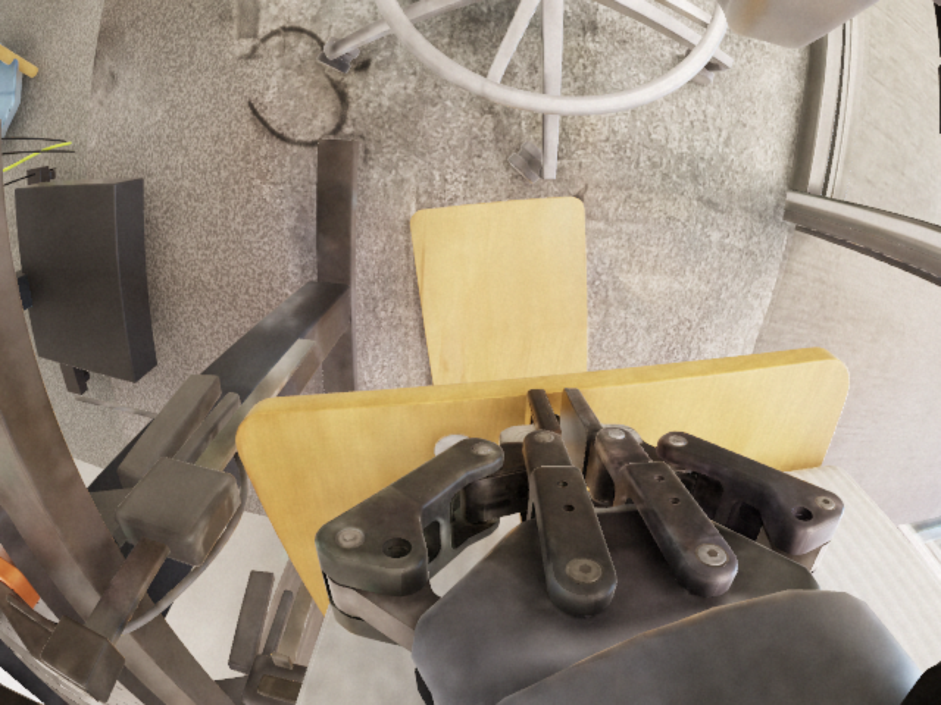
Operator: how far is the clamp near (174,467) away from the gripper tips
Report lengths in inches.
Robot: 7.7 in.
